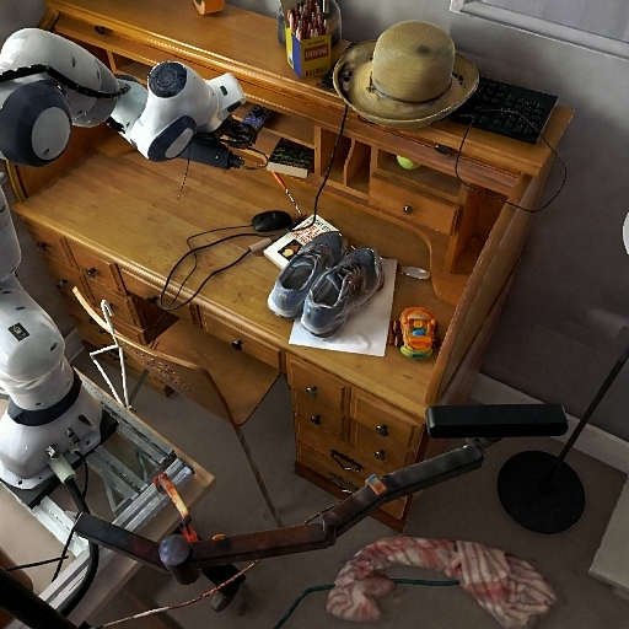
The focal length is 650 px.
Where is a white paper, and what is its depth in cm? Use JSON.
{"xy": [359, 324], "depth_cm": 147.8}
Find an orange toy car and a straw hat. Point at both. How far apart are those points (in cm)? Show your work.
Orange toy car: pixel (417, 335), depth ≈ 138.5 cm
Straw hat: pixel (406, 60), depth ≈ 115.4 cm
Gap in the image plane ≈ 50.0 cm
Depth gap = 138.5 - 115.4 = 23.1 cm
Total distance = √(gap in the image plane² + depth gap²) = √(50.0² + 23.1²) = 55.1 cm
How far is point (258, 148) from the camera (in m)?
1.618
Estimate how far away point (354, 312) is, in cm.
149.9
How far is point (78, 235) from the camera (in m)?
1.665
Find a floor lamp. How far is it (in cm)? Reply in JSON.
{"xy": [543, 510], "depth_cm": 193.0}
